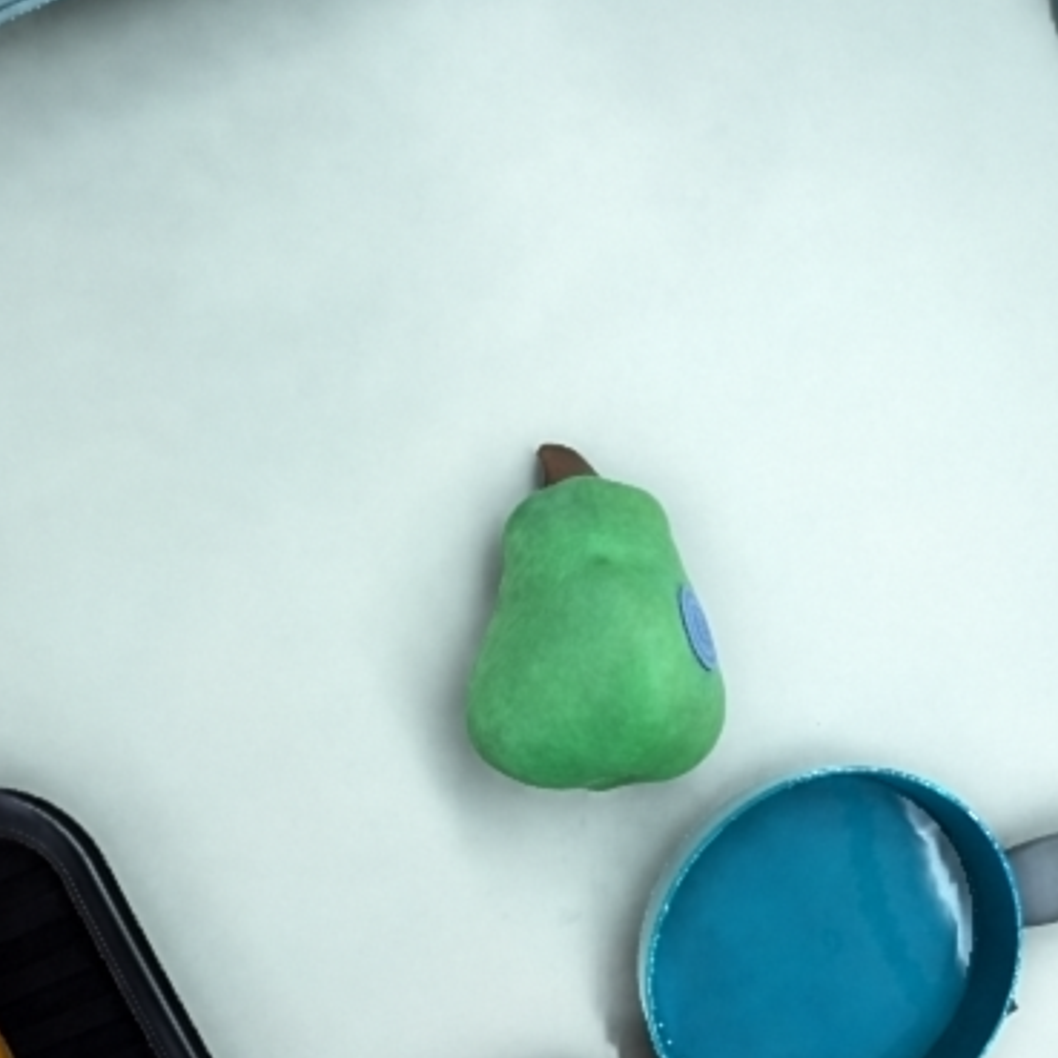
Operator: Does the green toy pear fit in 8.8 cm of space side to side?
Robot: Yes.
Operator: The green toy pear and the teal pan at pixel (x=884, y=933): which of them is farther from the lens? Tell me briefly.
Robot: The teal pan, I'd say.
